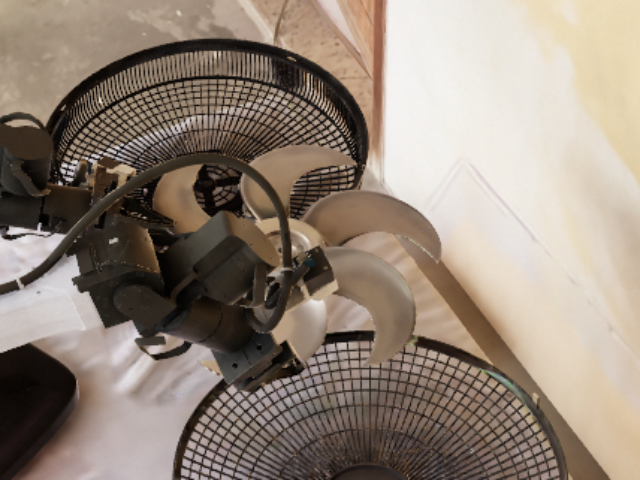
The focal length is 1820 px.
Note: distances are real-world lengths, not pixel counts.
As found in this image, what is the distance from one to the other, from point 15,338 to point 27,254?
0.773 m

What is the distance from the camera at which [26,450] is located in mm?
2087

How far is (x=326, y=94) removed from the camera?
8.161 feet

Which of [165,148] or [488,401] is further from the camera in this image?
[165,148]

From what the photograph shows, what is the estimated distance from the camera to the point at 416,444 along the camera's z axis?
211.7cm

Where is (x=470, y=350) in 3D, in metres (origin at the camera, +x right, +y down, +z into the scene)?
(0.183, 0.135, 2.229)

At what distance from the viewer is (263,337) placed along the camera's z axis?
1.720 meters

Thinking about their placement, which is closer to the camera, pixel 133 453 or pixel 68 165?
pixel 133 453

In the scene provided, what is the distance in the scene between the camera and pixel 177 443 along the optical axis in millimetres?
2127

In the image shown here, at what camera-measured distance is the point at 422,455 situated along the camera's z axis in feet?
6.905

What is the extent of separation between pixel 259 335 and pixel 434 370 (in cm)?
46.4

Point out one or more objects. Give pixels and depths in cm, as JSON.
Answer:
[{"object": "silver fan blades", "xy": [352, 208], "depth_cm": 218.4}]

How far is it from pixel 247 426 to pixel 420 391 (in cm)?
21.3

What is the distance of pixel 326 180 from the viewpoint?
2427 millimetres

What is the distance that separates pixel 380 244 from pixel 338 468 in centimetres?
39.5

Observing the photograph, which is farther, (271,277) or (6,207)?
(6,207)

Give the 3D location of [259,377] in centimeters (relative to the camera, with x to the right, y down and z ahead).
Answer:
(-5.8, 13.2, 174.0)

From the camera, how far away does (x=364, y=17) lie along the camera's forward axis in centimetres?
371.5
